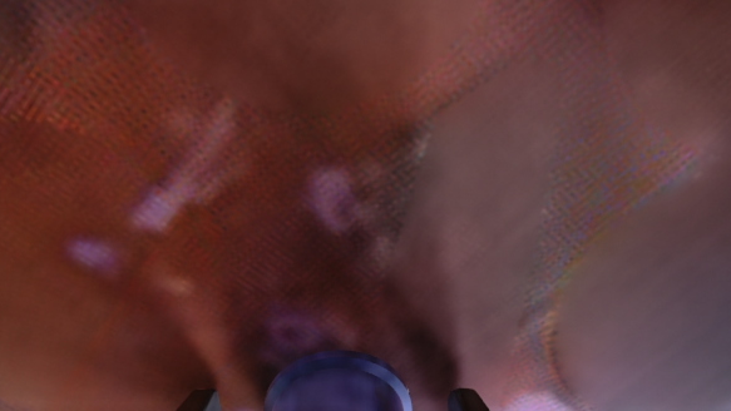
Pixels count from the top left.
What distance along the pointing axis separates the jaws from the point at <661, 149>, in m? Approximately 0.010 metres
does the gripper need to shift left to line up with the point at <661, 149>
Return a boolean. False
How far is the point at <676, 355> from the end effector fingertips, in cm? Approximately 7.7 centimetres
